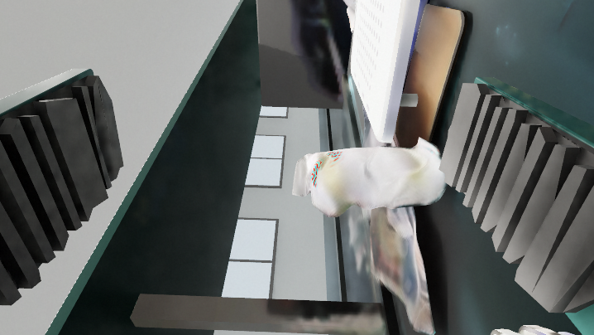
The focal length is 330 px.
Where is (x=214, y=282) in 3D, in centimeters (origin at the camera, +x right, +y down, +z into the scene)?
(-35.5, 49.4, 143.7)

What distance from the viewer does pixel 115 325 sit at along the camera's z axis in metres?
0.645

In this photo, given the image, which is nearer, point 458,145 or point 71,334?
point 458,145

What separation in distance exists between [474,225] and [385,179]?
12.0 cm

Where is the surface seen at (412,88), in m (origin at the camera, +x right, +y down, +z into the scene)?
(0.199, -0.137, 0.577)

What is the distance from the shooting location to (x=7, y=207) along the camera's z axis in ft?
0.159

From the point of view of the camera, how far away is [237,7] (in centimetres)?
178.3

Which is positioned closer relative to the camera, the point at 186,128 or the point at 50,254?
the point at 50,254

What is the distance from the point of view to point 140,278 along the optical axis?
74.2cm

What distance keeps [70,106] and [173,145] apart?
0.902 m

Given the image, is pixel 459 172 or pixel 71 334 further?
pixel 71 334

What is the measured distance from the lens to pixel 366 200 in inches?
19.36

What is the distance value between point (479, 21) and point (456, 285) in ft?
1.111

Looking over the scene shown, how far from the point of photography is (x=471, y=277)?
407 millimetres

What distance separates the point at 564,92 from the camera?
274 millimetres

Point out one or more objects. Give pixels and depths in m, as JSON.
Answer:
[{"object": "crumpled sheet", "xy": [389, 235], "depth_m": 0.680}, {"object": "white tray", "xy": [388, 62], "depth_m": 0.138}]

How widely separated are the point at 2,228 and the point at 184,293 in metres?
1.112

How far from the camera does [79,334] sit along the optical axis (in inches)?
21.17
